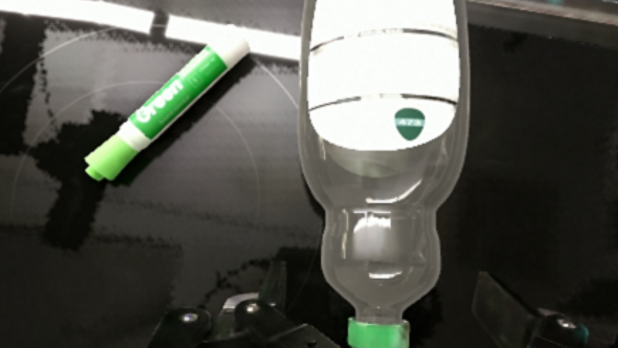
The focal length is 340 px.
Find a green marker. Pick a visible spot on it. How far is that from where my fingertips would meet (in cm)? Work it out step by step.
Where the fingertips would meet: at (376, 273), depth: about 16.9 cm
Green marker: at (182, 94), depth: about 20.0 cm
Forward = object depth - fingertip depth = 20.0 - 16.9 = 3.1 cm
Right of the fingertips: about -10.7 cm
Down from the fingertips: about -9.9 cm
Straight-line distance = sqrt(forward^2 + right^2 + down^2) = sqrt(3.1^2 + (-10.7)^2 + (-9.9)^2) = 14.9 cm
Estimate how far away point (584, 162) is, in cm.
20.7
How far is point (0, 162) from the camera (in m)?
0.213
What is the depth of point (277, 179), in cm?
20.9
